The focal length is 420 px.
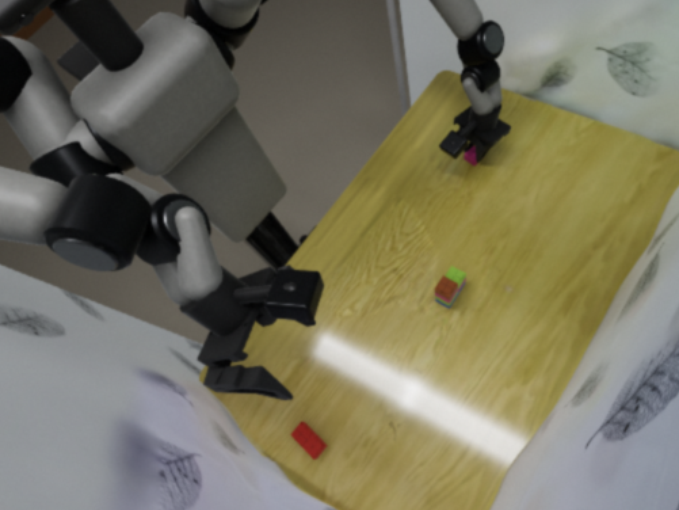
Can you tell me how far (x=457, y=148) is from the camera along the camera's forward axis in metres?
0.827

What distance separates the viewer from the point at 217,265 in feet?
1.253

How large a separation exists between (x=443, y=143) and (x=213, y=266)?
2.017 ft

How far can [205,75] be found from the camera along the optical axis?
0.572m

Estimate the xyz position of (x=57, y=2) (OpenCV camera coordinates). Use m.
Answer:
(-0.312, -0.280, 0.464)

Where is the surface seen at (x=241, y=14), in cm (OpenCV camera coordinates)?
(-12.6, -30.9, 53.7)

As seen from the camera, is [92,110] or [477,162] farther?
[477,162]

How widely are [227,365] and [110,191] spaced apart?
0.194 metres

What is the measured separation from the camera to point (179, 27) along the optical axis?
0.546 metres

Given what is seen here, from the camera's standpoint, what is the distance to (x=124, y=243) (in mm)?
324

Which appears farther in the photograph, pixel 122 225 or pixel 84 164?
pixel 84 164

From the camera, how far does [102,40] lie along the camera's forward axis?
0.500 m

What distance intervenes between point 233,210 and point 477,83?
1.701 ft

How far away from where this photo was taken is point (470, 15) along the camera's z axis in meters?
0.701

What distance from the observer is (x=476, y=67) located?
0.767m

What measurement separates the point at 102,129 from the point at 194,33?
0.562 feet

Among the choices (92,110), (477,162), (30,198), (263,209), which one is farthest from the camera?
(477,162)
